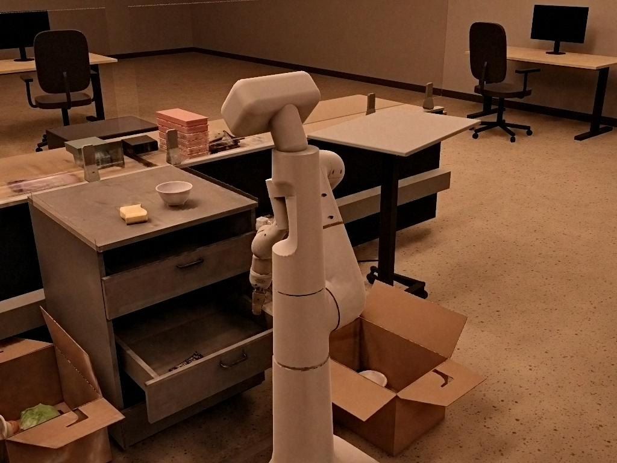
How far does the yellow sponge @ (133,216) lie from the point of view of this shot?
In camera coordinates, the yellow sponge @ (133,216) has a depth of 2.19 m.
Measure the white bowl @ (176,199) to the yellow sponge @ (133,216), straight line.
In the real scene, the white bowl @ (176,199) and the yellow sponge @ (133,216) are separated by 0.18 m, point to point.
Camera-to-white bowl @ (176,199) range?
From the lens, the white bowl @ (176,199) is about 2.32 m away.
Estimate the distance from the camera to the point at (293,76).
The camera sees the point at (293,76) at a depth of 1.61 m.
